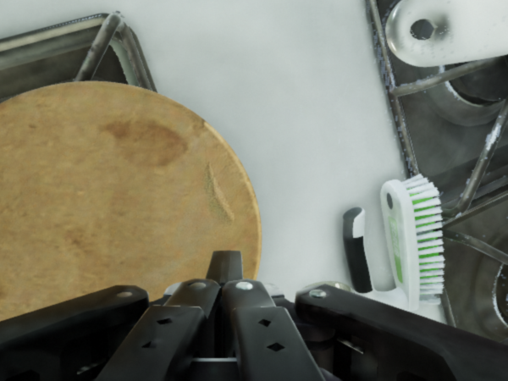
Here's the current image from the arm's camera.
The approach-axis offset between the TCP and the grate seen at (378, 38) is 15.6 centimeters.
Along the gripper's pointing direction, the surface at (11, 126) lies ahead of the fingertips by 4.9 centimeters.
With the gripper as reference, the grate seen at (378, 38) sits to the right.
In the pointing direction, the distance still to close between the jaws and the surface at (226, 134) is 13.2 centimeters.
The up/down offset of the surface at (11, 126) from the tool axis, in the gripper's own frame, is 5.9 centimeters up.
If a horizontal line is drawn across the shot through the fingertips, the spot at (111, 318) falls below it.
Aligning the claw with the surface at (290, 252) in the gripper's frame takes 4.5 centimeters to the right and 3.2 centimeters down.
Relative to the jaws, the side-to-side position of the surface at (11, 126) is 10.7 centimeters to the left.
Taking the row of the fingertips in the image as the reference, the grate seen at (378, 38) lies above it.
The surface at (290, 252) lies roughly 15.7 centimeters from the fingertips.
